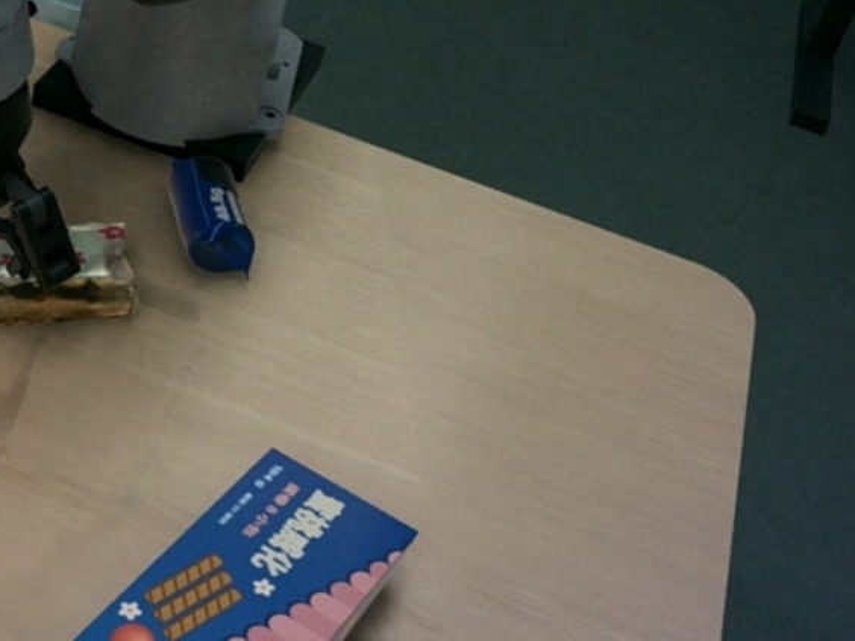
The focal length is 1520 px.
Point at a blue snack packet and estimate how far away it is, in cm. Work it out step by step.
Position in the image: (199, 203)
Opposite edges: (179, 229), (242, 207)
Size in the image = √((242 − 179)² + (229 − 207)²) = 67 px
Physical size ≈ 4.6 cm
Depth = focal length × physical size / size in the image = 1520 × 4.6 / 67 = 104.4 cm
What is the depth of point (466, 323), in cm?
106.4
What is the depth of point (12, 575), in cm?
80.4
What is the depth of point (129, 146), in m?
1.133
